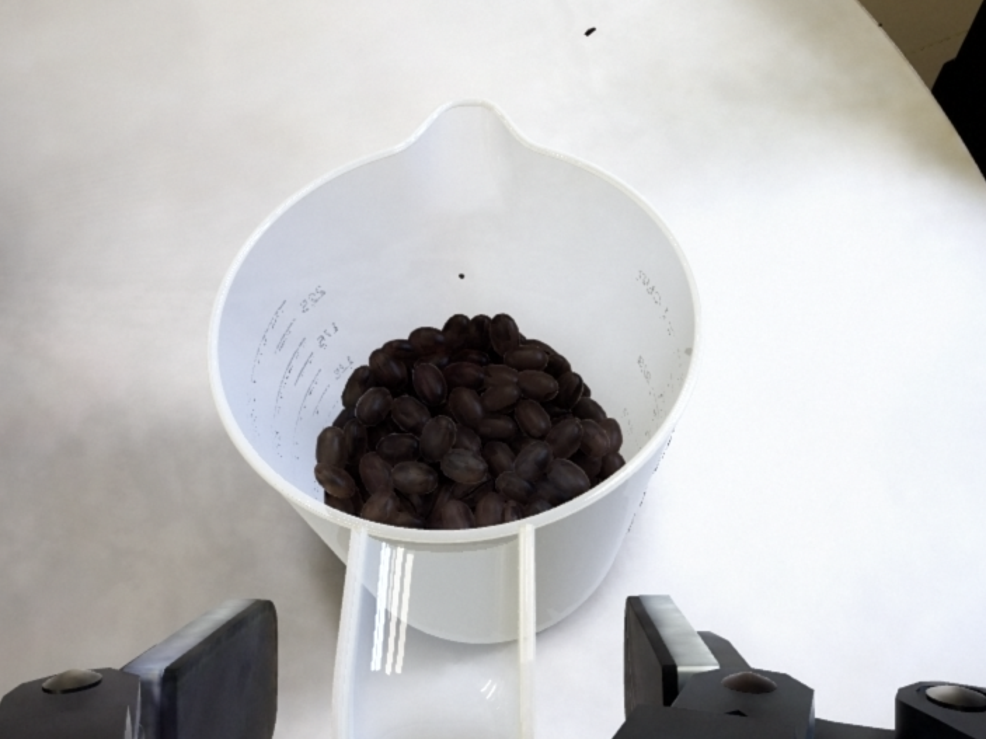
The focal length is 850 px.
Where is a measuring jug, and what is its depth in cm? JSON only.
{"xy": [442, 254], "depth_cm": 18.9}
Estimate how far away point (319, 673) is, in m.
0.194
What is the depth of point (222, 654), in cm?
10.7
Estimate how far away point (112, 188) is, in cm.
27.9
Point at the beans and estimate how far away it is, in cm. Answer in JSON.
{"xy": [515, 411], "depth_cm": 19.7}
